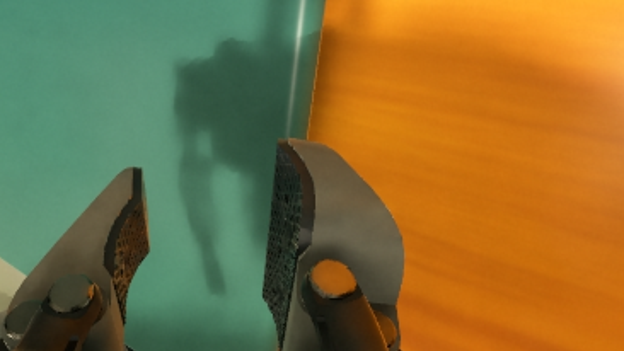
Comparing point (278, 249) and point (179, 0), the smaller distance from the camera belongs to point (278, 249).
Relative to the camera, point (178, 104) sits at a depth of 18.7 cm.
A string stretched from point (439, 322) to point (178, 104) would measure 14.1 cm.
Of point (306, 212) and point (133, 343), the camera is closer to point (306, 212).
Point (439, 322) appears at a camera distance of 19.5 cm.
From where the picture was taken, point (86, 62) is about 20.1 cm away.
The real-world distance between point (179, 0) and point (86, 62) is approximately 7.2 cm.
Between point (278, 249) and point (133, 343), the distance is 21.1 cm.
